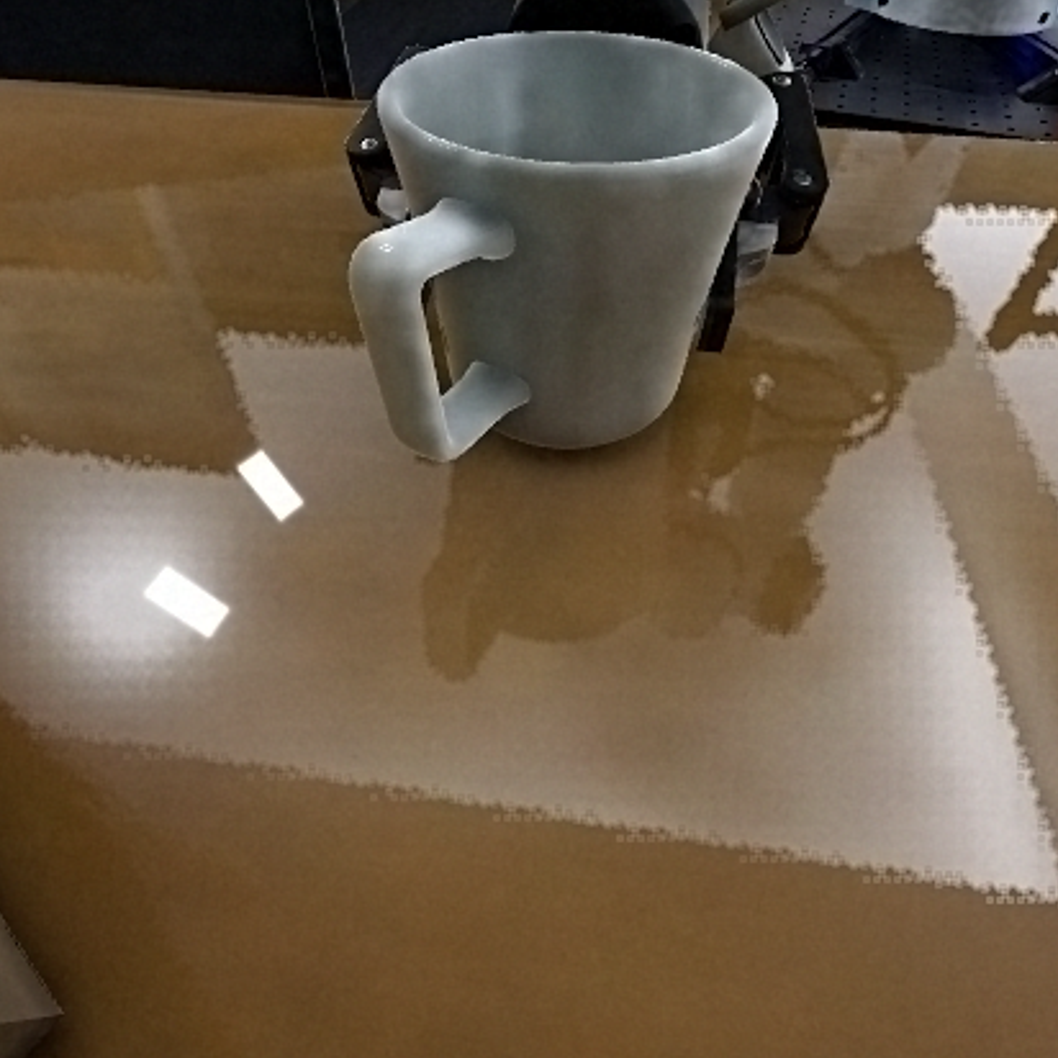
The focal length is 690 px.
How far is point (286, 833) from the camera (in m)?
0.135
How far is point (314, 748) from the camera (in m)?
0.146
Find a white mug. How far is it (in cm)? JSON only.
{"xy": [576, 196], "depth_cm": 13.8}
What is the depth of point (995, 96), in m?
0.581
